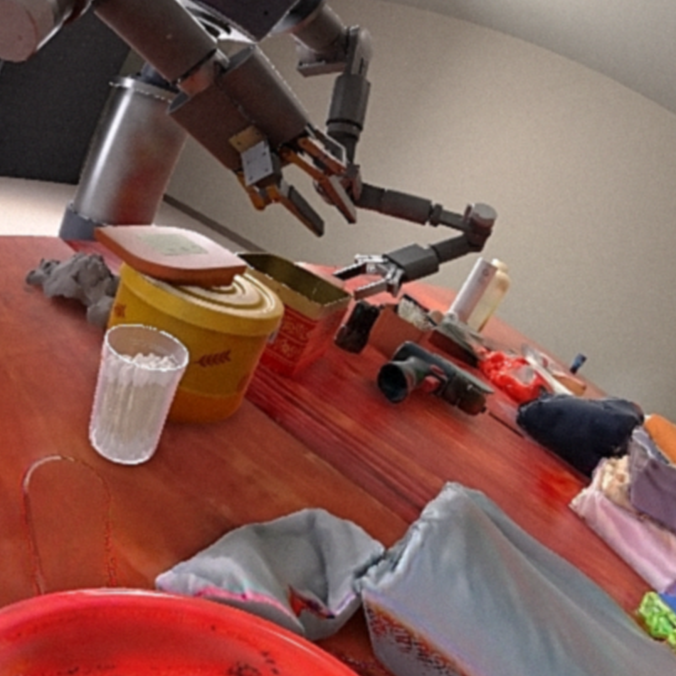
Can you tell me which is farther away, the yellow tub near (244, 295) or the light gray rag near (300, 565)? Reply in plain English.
Of the yellow tub near (244, 295) and the light gray rag near (300, 565), the one with the larger depth is the yellow tub.
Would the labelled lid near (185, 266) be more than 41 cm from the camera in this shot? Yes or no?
no
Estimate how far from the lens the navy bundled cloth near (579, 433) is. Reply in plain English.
Along the camera's viewing axis, the navy bundled cloth near (579, 433) is 70.9 cm out.
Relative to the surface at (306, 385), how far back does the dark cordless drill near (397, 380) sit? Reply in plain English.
Behind the surface at (306, 385), at a greater camera distance, sits the dark cordless drill near (397, 380), by 12.0 cm.
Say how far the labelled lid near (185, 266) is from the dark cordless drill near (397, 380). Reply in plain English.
The straight-line distance between the labelled lid near (185, 266) and the dark cordless drill near (397, 380) is 38.8 cm.
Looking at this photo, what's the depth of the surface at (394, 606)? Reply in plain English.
From the viewpoint of this photo, the surface at (394, 606) is 20.7 cm away.
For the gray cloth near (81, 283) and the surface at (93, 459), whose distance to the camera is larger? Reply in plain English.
Of the gray cloth near (81, 283) and the surface at (93, 459), the more distant from the viewpoint is the gray cloth near (81, 283).
